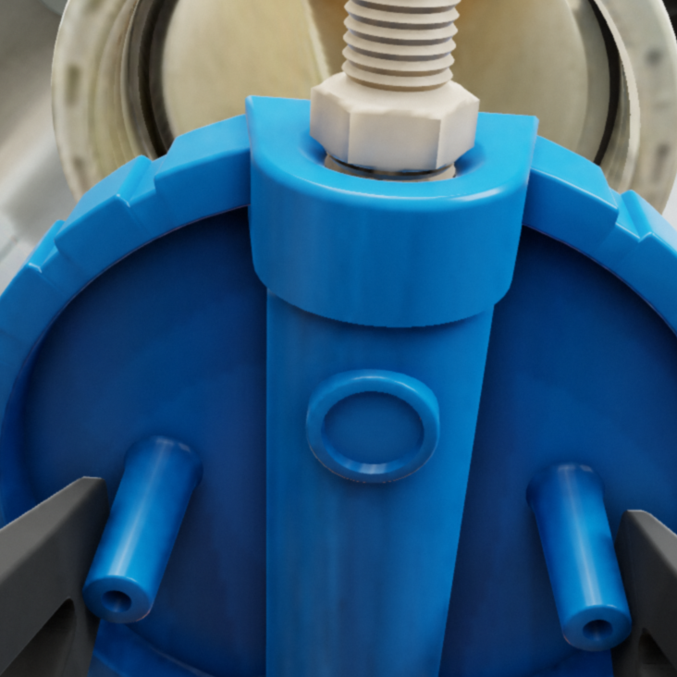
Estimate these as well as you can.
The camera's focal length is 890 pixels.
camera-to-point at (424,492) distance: 0.100 m
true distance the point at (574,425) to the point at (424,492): 0.029 m
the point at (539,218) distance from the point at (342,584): 0.048 m
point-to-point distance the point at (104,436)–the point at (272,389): 0.035 m
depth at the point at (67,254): 0.101 m
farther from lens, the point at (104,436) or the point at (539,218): The point at (104,436)
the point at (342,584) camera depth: 0.106 m
